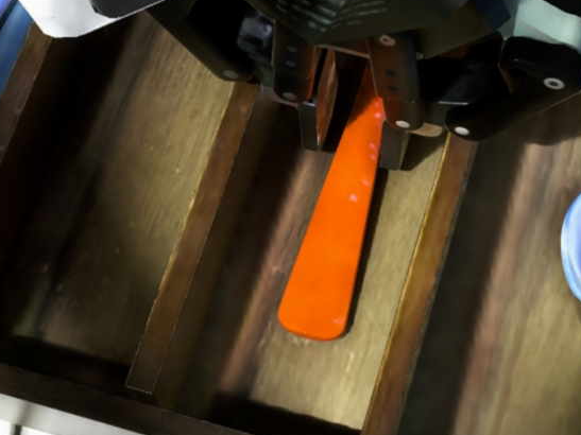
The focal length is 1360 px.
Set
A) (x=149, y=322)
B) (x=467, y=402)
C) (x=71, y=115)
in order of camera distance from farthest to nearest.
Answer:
1. (x=71, y=115)
2. (x=467, y=402)
3. (x=149, y=322)

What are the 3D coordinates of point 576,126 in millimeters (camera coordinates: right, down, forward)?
(99, -31, 467)

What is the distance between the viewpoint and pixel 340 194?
17.74 inches

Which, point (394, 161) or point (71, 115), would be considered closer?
point (394, 161)

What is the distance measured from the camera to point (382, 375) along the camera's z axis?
1.295ft

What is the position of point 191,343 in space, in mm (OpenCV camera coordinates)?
(-31, 40, 434)

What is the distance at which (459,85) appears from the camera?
40.5 centimetres

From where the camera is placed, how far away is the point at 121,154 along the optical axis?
47.1cm

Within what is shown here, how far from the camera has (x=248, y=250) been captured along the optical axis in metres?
0.46

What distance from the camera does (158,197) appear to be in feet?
1.52

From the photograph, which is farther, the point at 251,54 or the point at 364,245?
the point at 364,245

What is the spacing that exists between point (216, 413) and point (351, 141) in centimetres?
10.1

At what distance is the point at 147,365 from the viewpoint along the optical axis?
0.40m

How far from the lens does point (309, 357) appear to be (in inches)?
17.33

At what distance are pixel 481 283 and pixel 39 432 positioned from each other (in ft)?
0.51

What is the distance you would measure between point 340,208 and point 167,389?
0.08 m

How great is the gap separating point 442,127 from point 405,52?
0.06 metres
